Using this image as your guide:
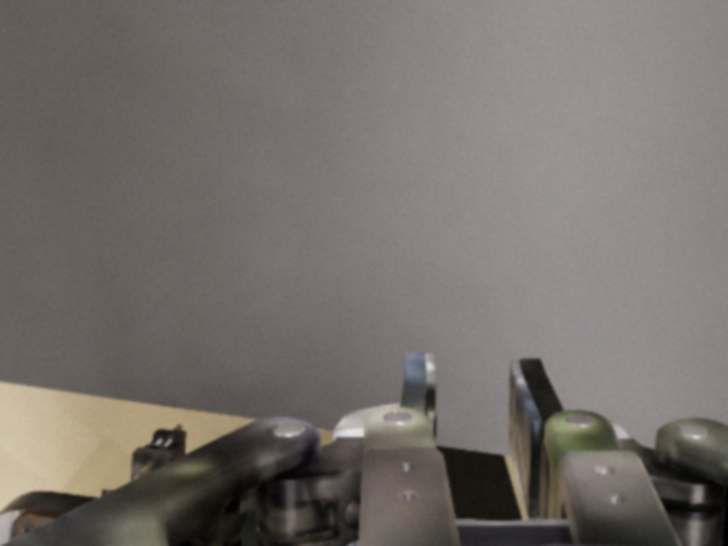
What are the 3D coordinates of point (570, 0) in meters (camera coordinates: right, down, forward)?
(0.135, -0.177, 0.548)

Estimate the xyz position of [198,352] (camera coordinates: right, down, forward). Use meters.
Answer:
(-0.112, 0.054, 0.602)

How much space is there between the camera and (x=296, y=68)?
565 mm

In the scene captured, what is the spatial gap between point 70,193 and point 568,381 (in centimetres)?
36.1

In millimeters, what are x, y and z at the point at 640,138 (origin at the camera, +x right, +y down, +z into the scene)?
(185, -90, 561)

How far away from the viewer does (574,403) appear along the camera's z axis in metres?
0.594

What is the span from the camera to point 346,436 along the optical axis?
0.159m

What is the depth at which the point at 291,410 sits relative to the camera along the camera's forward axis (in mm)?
606

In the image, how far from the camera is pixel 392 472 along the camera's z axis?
119mm

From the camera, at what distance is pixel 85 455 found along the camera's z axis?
140.8 centimetres

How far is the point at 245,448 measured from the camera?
13.9 cm

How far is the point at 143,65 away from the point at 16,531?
0.308 m

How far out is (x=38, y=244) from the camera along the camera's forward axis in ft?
1.951

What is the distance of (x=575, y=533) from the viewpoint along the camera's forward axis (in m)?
0.107
